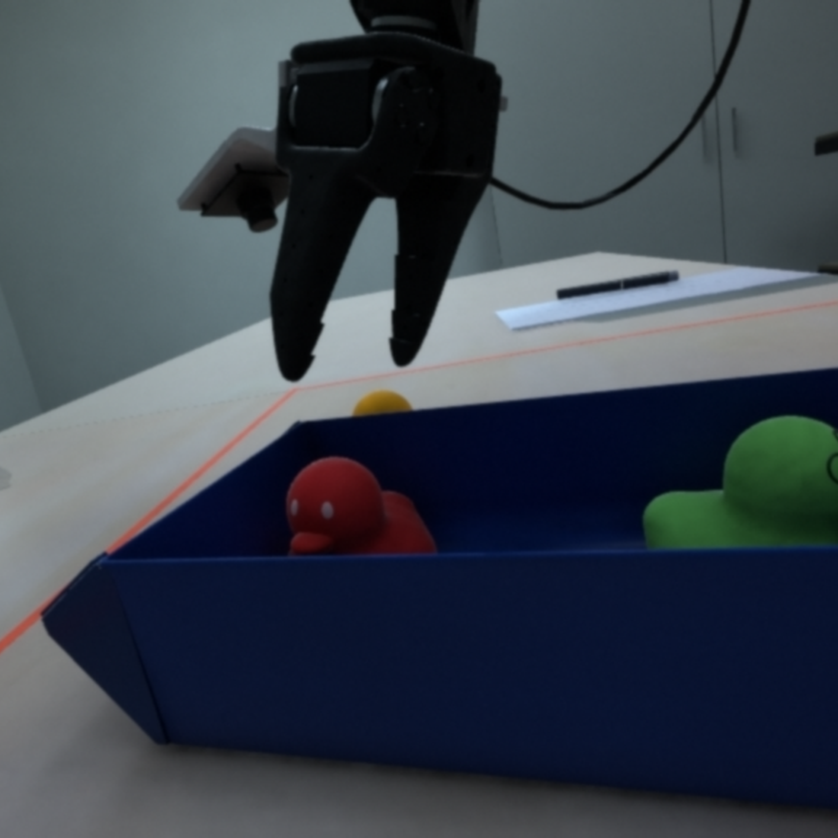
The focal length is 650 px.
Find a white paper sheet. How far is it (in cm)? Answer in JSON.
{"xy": [717, 282], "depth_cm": 69.1}
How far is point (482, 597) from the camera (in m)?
0.109
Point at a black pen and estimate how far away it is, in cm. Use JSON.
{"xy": [637, 282], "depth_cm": 76.2}
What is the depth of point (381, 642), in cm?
11.8
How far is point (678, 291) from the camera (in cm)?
68.3
